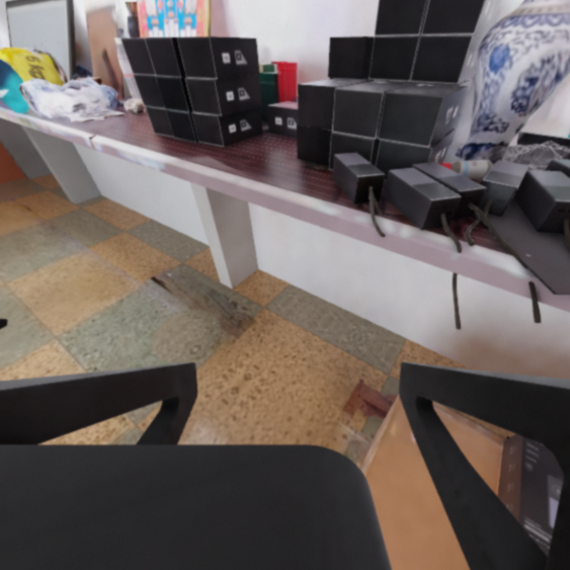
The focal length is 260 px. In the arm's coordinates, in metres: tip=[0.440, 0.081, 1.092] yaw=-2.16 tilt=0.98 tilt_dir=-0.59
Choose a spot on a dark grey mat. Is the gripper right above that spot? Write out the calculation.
Dark grey mat: pixel (540, 248)
Going straight down, the gripper lands at: (304, 537)
Gap right in the picture ≈ 0.333 m
Gap up in the picture ≈ 0.252 m
Picture right, in the arm's axes = (cos(yaw), sin(yaw)) = (cos(-2.16), sin(-2.16)) = (-0.556, -0.831)
Picture up, in the arm's axes = (-sin(yaw), cos(yaw)) = (0.831, -0.556)
Move = gap right · picture right + gap up · picture up = 0.333 · (-0.556, -0.831) + 0.252 · (0.831, -0.556) = (0.024, -0.417) m
Target = tip + move = (0.440, 0.081) + (0.024, -0.417) = (0.464, -0.336) m
Distance to move = √(0.024² + (-0.417)²) = 0.418 m
Lined up (within 0.02 m)? 0.418 ≥ 0.02, so no
